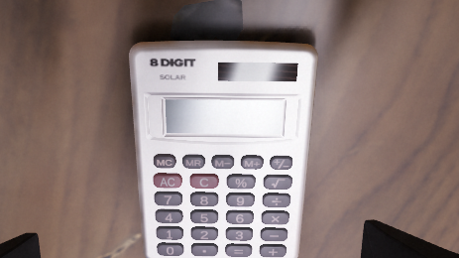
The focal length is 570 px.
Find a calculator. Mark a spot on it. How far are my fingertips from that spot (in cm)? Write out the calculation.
Where the fingertips would meet: at (201, 249), depth ≈ 14.0 cm
Calculator: at (237, 178), depth ≈ 19.1 cm
Forward = object depth - fingertip depth = 19.1 - 14.0 = 5.1 cm
Right of the fingertips ≈ 1.1 cm
Down from the fingertips ≈ -1.0 cm
Total distance = sqrt(forward^2 + right^2 + down^2) = sqrt(5.1^2 + 1.1^2 + (-1.0)^2) = 5.3 cm
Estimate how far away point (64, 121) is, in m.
0.192
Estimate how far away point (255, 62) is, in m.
0.172
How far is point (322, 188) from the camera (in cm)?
20.3
